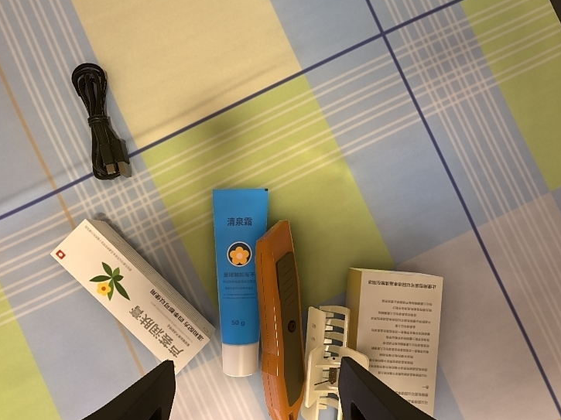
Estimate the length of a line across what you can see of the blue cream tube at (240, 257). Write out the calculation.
True size ≈ 14.2 cm
Opposite edges: (240, 188), (240, 376)
Size in pixels = 376 − 188 = 188 px
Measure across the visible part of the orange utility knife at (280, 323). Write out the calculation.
True size ≈ 3.2 cm
Opposite edges: (260, 325), (301, 322)
Size in pixels = √((301 − 260)² + (325 − 322)²) = 41 px
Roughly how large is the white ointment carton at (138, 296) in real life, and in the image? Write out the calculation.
True size ≈ 12.6 cm
Opposite edges: (71, 232), (197, 353)
Size in pixels = √((197 − 71)² + (353 − 232)²) = 175 px
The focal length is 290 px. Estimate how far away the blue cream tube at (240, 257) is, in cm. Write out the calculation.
Depth = focal length × true size / size in pixels = 290 × 14.2 / 188 = 21.9 cm
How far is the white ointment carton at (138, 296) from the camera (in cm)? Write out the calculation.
Depth = focal length × true size / size in pixels = 290 × 12.6 / 175 = 20.9 cm
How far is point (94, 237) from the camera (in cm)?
20.8
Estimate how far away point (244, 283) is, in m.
0.218
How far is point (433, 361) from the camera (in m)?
0.209
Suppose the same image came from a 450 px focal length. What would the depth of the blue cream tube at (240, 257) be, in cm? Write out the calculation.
Depth = focal length × true size / size in pixels = 450 × 14.2 / 188 = 34.0 cm
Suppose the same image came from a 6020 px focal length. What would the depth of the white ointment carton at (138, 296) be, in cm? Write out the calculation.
Depth = focal length × true size / size in pixels = 6020 × 12.6 / 175 = 433.4 cm
